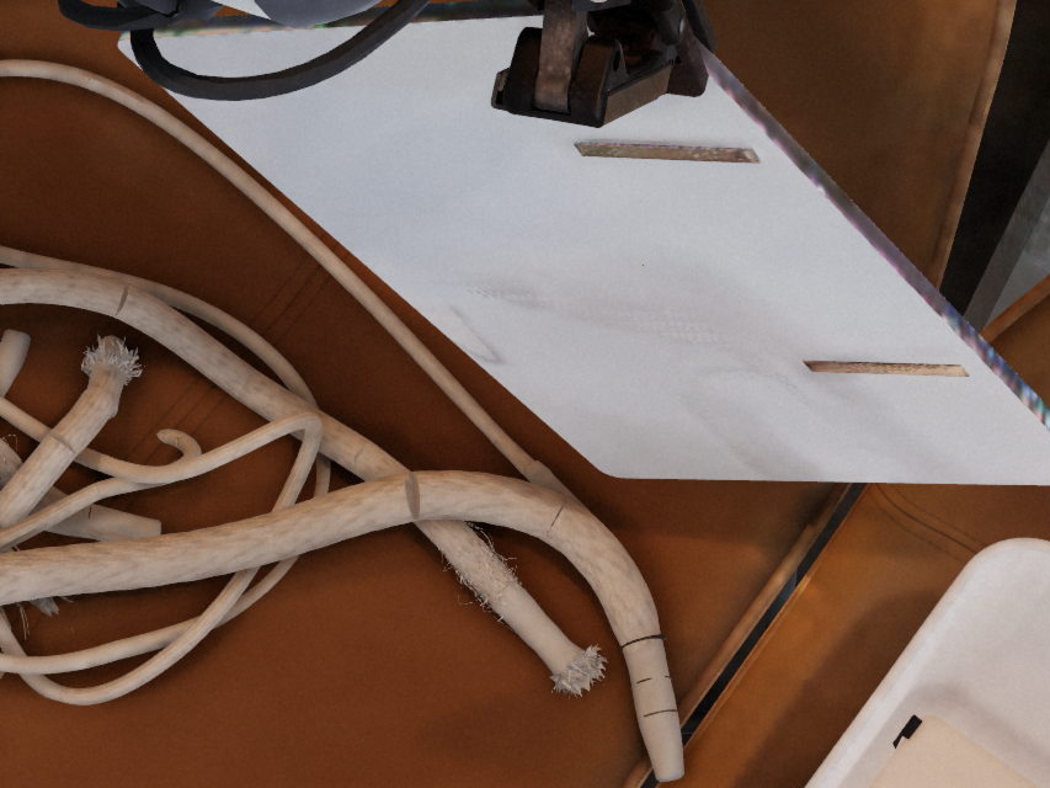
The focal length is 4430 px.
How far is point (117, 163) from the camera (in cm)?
171.2
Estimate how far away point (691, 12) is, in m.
1.238
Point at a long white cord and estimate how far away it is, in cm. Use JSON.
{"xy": [451, 385], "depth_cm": 169.2}
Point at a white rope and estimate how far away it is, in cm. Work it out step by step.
Pixel: (252, 388)
Opposite edges: (13, 268), (376, 445)
Apparent size = sqrt((376 - 13)^2 + (445 - 268)^2) = 404 px
Real size: about 15.1 cm
Distance from the camera = focal length * real size / apparent size = 4430 * 15.1 / 404 = 165.6 cm
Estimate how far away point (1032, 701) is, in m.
1.610
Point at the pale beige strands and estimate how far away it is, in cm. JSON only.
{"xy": [26, 530], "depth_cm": 163.8}
